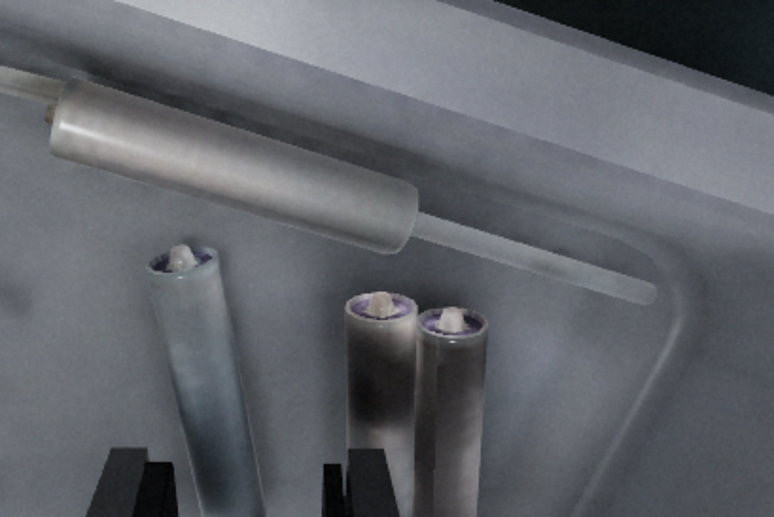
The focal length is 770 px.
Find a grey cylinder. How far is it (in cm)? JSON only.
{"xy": [80, 139], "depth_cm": 9.4}
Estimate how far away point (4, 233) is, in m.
0.114
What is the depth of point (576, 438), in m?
0.127
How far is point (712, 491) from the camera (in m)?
0.111
